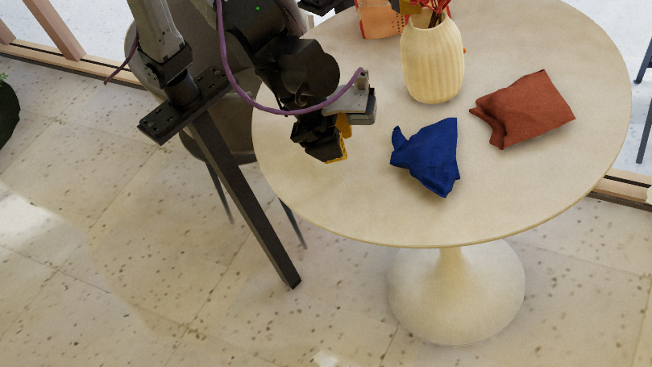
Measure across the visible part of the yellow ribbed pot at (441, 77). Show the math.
Real size ~ 10.9 cm
Edge pixels: (400, 58), (463, 52)
Size in the image = sqrt((463 - 400)**2 + (58 - 52)**2) = 63 px
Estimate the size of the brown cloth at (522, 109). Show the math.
Real size ~ 13.1 cm
Edge pixels: (490, 126), (559, 92)
Size in the image = sqrt((559 - 490)**2 + (126 - 92)**2) = 77 px
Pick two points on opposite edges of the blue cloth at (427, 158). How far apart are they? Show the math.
Real size ~ 10.9 cm
Edge pixels: (390, 160), (456, 157)
Size in the image = sqrt((456 - 390)**2 + (160 - 157)**2) = 66 px
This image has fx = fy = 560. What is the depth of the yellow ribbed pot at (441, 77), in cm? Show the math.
Distance = focal length * real size / size in the image = 560 * 10.9 / 63 = 96.9 cm
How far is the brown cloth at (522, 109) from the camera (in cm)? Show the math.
Distance = focal length * real size / size in the image = 560 * 13.1 / 77 = 95.3 cm
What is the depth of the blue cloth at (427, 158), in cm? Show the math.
Distance = focal length * real size / size in the image = 560 * 10.9 / 66 = 92.5 cm
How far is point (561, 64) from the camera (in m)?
1.038
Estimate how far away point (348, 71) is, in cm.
113.6
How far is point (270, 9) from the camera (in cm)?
74.6
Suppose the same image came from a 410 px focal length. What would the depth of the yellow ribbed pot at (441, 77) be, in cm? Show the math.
Distance = focal length * real size / size in the image = 410 * 10.9 / 63 = 70.9 cm
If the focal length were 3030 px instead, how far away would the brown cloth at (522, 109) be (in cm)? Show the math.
Distance = focal length * real size / size in the image = 3030 * 13.1 / 77 = 515.5 cm
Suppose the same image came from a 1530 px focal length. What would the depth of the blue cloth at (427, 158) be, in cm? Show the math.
Distance = focal length * real size / size in the image = 1530 * 10.9 / 66 = 252.7 cm
